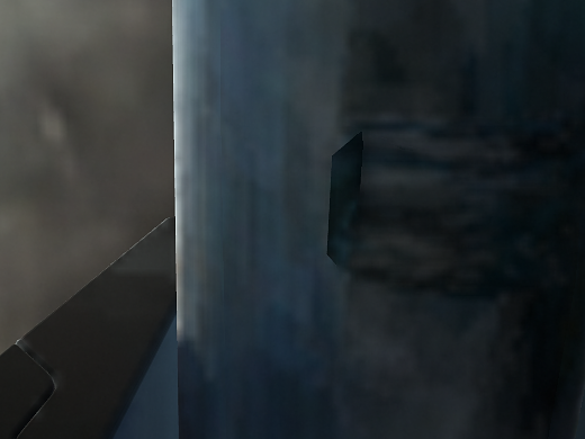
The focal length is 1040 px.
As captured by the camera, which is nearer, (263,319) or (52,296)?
(263,319)

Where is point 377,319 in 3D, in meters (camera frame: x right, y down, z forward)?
(0.004, 0.005, 0.053)

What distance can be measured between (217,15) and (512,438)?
0.087ft

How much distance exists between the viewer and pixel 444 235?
0.05 metres

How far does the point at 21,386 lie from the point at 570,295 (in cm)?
3.7

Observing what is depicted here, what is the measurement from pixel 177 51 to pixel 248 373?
1.8 cm

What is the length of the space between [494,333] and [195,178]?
0.71 inches

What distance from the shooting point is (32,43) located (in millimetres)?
147

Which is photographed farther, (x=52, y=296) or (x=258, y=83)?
(x=52, y=296)

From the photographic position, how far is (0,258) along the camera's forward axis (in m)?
0.16

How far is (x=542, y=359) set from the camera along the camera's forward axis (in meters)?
0.05

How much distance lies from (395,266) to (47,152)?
0.11m

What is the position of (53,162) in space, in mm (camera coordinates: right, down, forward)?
(-35, -8, 153)

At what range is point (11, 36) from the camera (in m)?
0.15

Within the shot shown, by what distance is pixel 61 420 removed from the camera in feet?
0.21

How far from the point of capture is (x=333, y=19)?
0.05m

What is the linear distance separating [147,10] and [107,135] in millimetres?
20

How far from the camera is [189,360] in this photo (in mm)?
64

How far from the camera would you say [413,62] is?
0.152 feet

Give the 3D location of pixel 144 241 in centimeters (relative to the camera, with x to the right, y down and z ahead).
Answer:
(-1.4, 0.2, 9.9)
